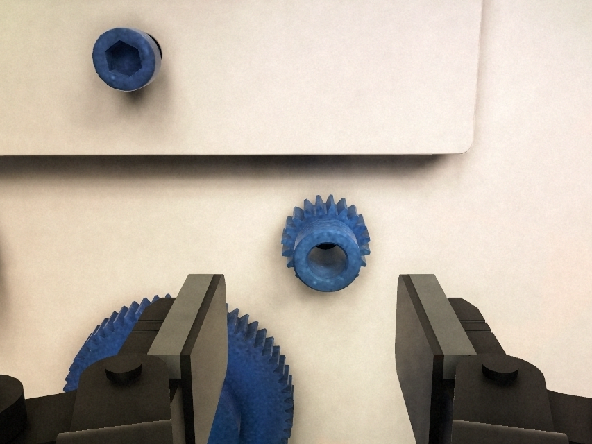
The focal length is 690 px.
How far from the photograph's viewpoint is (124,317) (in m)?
0.179

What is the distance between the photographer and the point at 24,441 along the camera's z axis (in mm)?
90

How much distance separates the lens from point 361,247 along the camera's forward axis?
17.1 cm

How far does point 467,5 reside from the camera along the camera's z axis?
15.0 cm

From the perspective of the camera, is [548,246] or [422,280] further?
[548,246]

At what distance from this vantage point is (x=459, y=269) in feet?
0.600

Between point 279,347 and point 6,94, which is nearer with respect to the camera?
point 6,94

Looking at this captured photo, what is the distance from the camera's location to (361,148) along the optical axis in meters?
0.160

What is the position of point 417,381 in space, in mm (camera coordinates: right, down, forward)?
(21, 27, 116)

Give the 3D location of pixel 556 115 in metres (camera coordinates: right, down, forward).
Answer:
(0.065, -0.027, 0.170)

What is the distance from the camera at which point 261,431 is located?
0.188m

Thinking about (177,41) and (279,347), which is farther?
(279,347)

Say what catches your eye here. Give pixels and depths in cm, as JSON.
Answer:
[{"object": "small blue bolt", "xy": [137, 53], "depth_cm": 14.5}]

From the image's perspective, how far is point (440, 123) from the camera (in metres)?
0.158

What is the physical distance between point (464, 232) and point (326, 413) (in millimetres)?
66

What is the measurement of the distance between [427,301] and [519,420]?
0.129 ft
